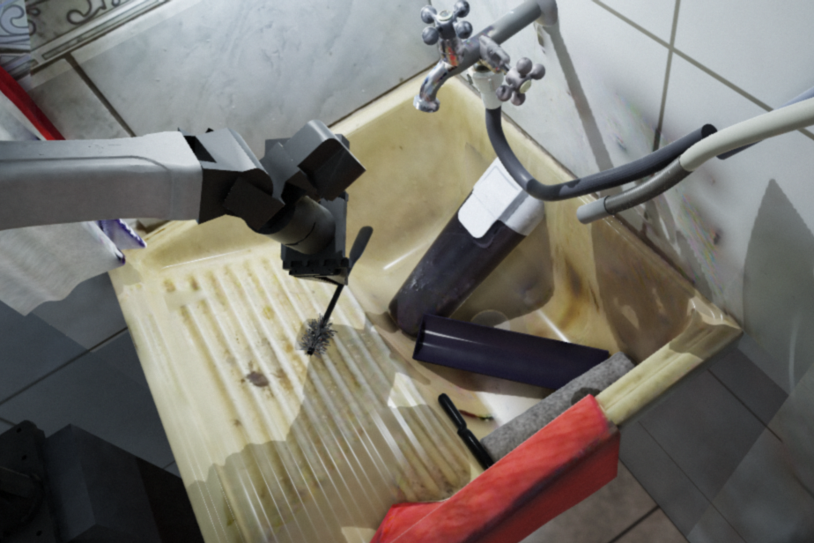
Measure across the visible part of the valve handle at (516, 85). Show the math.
Real span ≈ 4.3 cm
Opposite edges: (504, 102), (533, 64)
Span in the image = √((533 - 504)² + (102 - 64)²) = 48 px
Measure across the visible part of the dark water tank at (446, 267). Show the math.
Real span ≈ 9.8 cm
Opposite edges: (427, 250), (473, 291)
Span in the image = √((473 - 427)² + (291 - 250)²) = 62 px
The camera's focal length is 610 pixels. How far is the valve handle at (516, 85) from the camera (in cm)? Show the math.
Depth = focal length × real span / span in the image = 610 × 4.3 / 48 = 54.6 cm
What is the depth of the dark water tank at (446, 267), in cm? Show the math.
Depth = focal length × real span / span in the image = 610 × 9.8 / 62 = 96.4 cm
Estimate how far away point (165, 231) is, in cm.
89.3
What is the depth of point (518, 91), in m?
0.594
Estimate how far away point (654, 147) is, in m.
0.604
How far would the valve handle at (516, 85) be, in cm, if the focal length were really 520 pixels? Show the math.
Depth = focal length × real span / span in the image = 520 × 4.3 / 48 = 46.6 cm
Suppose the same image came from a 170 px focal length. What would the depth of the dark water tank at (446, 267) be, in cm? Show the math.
Depth = focal length × real span / span in the image = 170 × 9.8 / 62 = 26.9 cm
